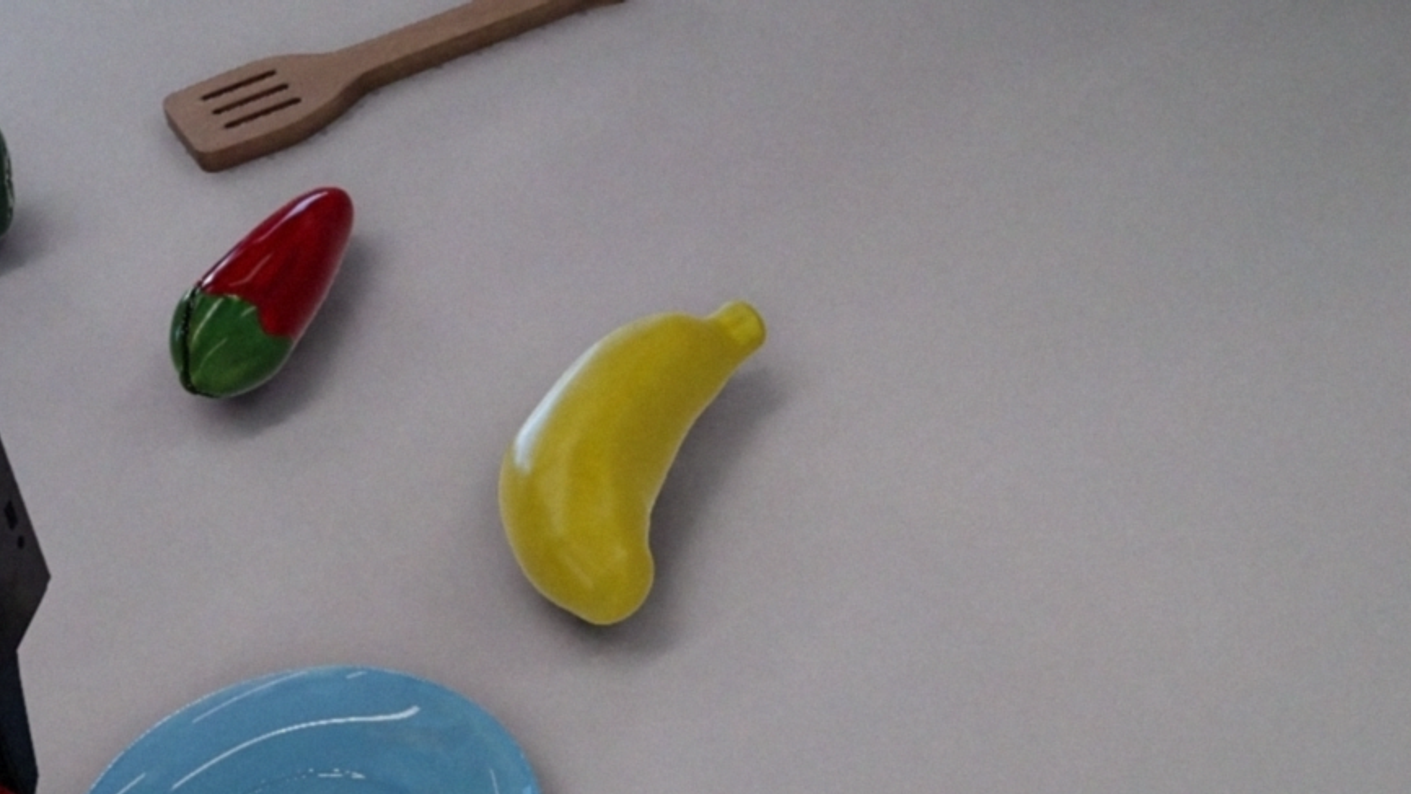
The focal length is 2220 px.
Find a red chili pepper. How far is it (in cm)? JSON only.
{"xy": [274, 284], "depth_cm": 52.3}
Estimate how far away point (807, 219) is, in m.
0.549
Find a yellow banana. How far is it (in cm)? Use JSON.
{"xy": [636, 429], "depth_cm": 46.1}
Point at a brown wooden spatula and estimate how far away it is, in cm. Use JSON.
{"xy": [269, 123], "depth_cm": 60.8}
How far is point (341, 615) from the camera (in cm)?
47.5
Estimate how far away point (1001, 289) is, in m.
0.517
